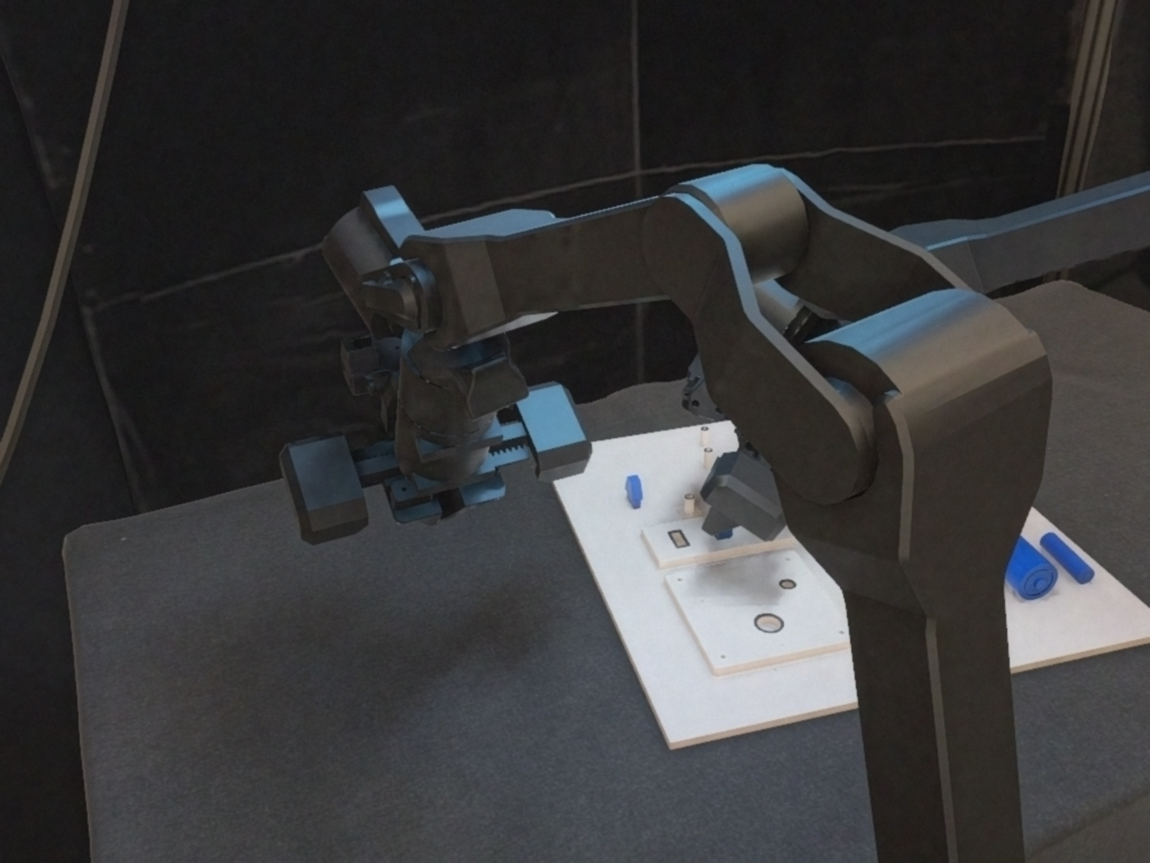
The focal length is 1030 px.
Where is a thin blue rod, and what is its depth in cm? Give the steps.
Pixel: (1055, 543)
Edge pixels: (1043, 536), (1090, 580)
Size in the image = sqrt((1090 - 1043)^2 + (580 - 536)^2) = 64 px
Real size: about 5.0 cm
Depth = focal length * real size / size in the image = 1030 * 5.0 / 64 = 80.5 cm
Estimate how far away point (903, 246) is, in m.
0.34
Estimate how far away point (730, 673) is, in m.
0.72
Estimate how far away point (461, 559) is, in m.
0.85
